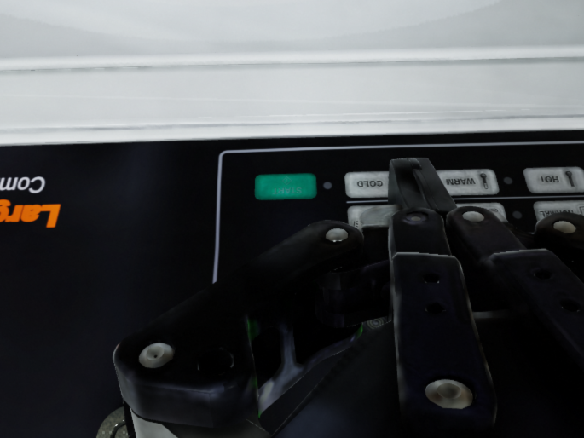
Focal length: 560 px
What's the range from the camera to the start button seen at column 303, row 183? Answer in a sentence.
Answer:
The depth of the start button seen at column 303, row 183 is 21.4 cm.
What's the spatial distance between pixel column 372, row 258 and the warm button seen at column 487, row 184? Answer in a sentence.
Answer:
Between pixel column 372, row 258 and the warm button seen at column 487, row 184, the distance is 10.9 cm.
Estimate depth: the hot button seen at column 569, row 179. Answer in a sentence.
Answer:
The distance from the camera to the hot button seen at column 569, row 179 is 21.3 cm.
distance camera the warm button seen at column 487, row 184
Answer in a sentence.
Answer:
Looking through the camera, the warm button seen at column 487, row 184 is about 21.3 cm away.
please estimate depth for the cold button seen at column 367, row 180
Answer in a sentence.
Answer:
The camera sees the cold button seen at column 367, row 180 at a depth of 21.5 cm.
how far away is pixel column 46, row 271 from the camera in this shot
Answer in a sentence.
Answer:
Pixel column 46, row 271 appears at a camera distance of 19.8 cm.
